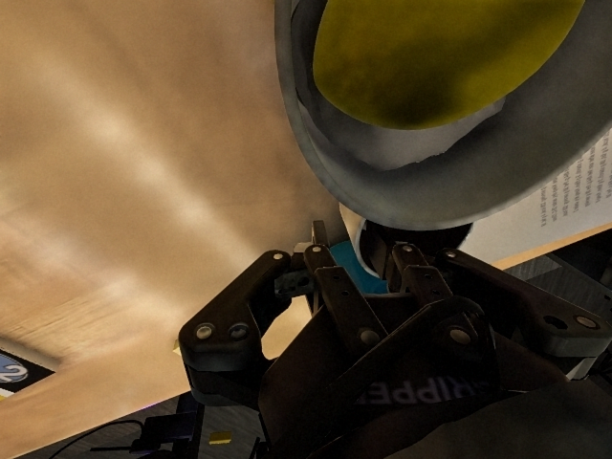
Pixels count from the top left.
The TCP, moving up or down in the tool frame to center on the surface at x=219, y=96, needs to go 8.1 centimeters up.
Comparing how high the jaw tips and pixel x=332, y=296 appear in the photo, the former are higher.
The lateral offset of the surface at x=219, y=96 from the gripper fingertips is 7.5 centimeters to the left.
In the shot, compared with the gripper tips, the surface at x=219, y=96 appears higher.
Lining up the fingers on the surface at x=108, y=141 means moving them 14.3 centimeters to the left and 5.6 centimeters up.
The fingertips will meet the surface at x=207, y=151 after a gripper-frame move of 8.8 centimeters to the left, 4.9 centimeters up and 2.4 centimeters forward.
